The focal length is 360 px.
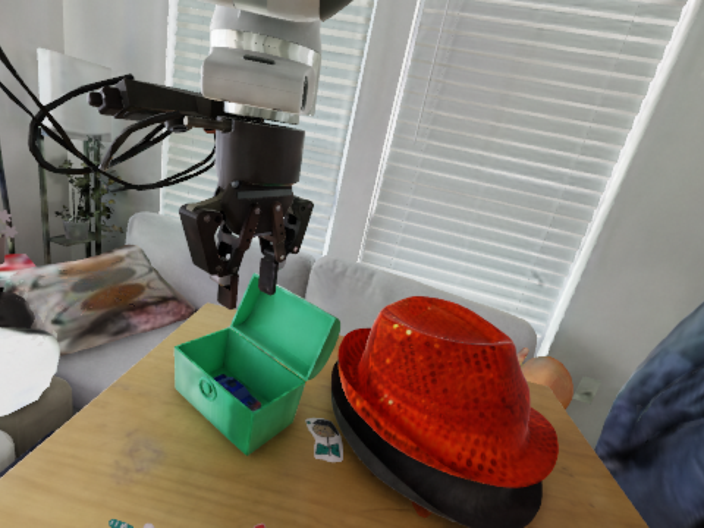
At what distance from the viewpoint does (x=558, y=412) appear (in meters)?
0.553

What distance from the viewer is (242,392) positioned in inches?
16.17

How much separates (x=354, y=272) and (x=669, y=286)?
45.81 inches

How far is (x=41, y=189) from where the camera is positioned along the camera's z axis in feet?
5.211

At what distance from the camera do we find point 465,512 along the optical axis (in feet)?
1.153

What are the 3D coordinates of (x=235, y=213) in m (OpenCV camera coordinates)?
(-0.101, -0.043, 0.306)

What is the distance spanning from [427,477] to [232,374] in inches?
10.10

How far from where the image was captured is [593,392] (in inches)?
61.10

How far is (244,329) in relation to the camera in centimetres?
46.5

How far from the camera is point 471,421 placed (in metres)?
0.346

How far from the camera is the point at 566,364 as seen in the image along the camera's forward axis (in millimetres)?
1547

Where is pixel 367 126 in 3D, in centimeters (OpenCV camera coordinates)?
(5.7, -55.6, 147.7)

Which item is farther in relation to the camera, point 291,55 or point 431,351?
point 431,351

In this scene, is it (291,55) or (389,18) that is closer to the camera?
(291,55)

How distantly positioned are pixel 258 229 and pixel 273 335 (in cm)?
17.2

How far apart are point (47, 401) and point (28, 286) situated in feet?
1.205

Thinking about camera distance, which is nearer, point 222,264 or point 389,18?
point 222,264
